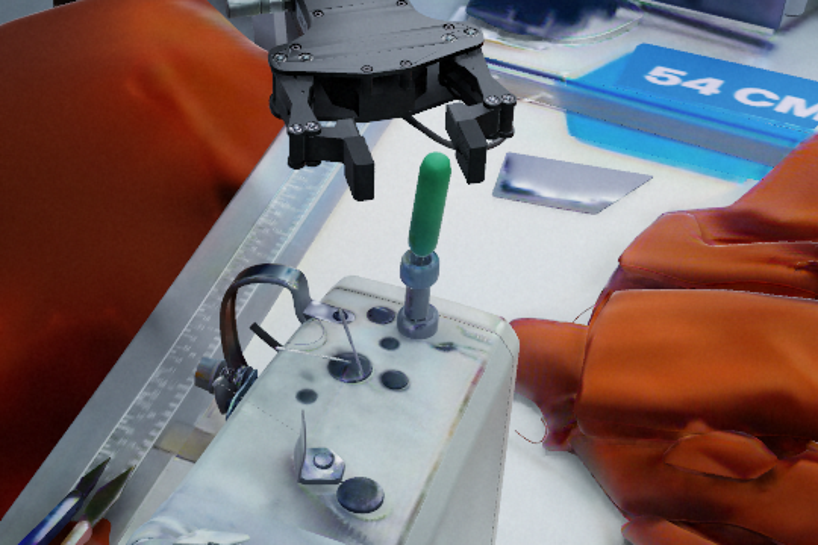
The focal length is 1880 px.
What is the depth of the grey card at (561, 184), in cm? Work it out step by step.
Physical size ≈ 8.3 cm
Edges: (498, 174), (625, 195)
Size in the image = √((625 − 498)² + (195 − 174)²) = 129 px
Depth = focal length × physical size ÷ size in the image = 1880 × 8.3 ÷ 129 = 121.0 cm
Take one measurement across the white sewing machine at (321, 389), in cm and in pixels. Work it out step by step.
Physical size ≈ 12.3 cm
Edges: (218, 377), (511, 412)
Size in the image = √((511 − 218)² + (412 − 377)²) = 295 px
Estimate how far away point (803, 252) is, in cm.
111.9
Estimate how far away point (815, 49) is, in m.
1.385
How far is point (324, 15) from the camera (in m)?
0.780
